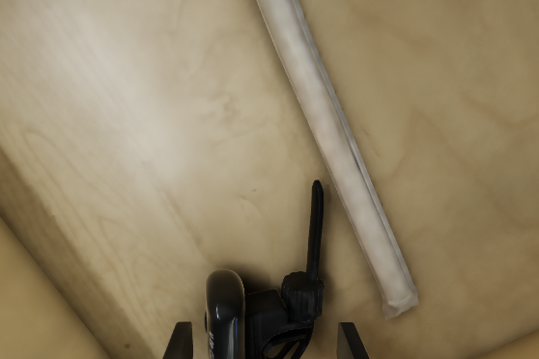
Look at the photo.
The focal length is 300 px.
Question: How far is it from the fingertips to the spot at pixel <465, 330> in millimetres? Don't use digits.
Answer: One hundred sixteen millimetres

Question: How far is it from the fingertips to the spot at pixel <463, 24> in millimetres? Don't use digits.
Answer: One hundred seventy-four millimetres

